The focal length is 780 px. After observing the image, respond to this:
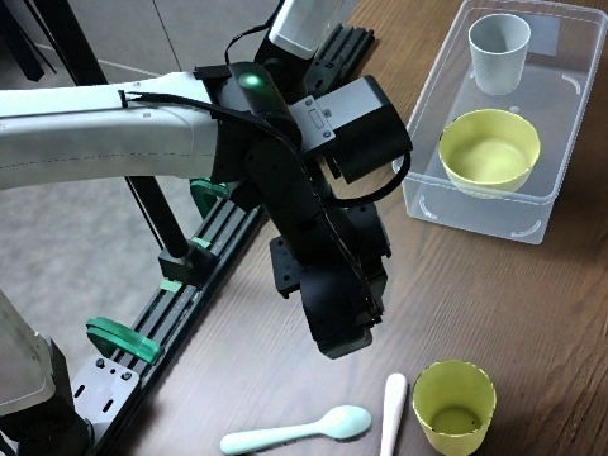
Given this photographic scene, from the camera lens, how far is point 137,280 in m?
1.906

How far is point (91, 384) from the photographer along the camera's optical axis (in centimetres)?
84.6

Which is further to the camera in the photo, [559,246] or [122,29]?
[122,29]

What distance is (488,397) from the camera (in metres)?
0.743

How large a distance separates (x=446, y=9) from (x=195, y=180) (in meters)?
0.469

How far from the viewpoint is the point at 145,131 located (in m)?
0.508

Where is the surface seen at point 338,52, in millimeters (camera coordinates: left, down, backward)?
(-51, -255, -1139)

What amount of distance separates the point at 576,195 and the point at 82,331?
4.180 feet

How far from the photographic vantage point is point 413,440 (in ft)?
2.608

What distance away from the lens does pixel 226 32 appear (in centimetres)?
193.0

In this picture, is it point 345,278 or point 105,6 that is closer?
point 345,278

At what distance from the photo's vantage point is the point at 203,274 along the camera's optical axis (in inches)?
36.60

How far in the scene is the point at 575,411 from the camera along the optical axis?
2.572 feet

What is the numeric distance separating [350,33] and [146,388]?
23.60 inches

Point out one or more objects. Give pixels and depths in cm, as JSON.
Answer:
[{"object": "yellow bowl", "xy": [480, 141], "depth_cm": 99.7}, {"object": "light gray cup", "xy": [500, 31], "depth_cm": 103.1}, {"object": "mint green spoon", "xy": [347, 414], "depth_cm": 80.9}, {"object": "yellow cup", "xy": [449, 398], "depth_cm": 79.4}]

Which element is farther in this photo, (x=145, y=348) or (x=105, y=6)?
(x=105, y=6)

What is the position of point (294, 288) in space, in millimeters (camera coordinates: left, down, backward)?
(8, 51, -662)

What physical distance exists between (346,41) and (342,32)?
0.050ft
